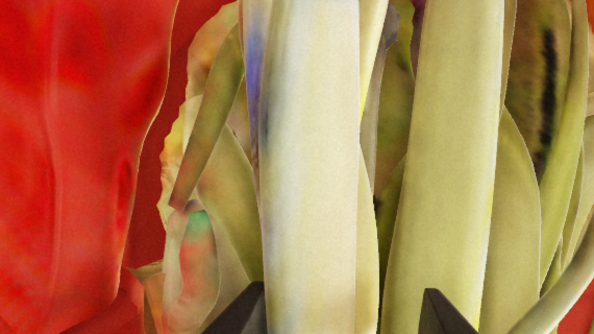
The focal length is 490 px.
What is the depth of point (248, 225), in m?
0.142
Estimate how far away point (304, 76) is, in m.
0.090
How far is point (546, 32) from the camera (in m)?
0.151
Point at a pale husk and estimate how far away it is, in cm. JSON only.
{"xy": [328, 144], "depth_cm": 9.3}
